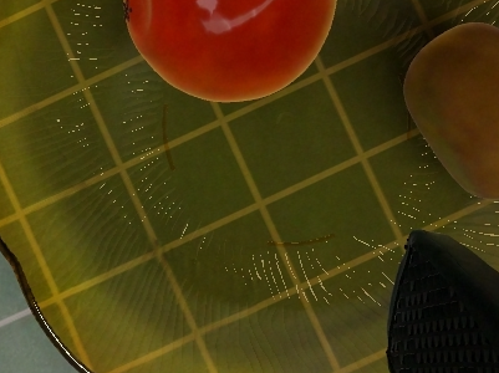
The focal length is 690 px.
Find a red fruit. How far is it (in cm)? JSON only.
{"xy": [264, 19], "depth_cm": 21.5}
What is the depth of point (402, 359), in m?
0.113
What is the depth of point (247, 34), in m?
0.217
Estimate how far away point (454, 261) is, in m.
0.100
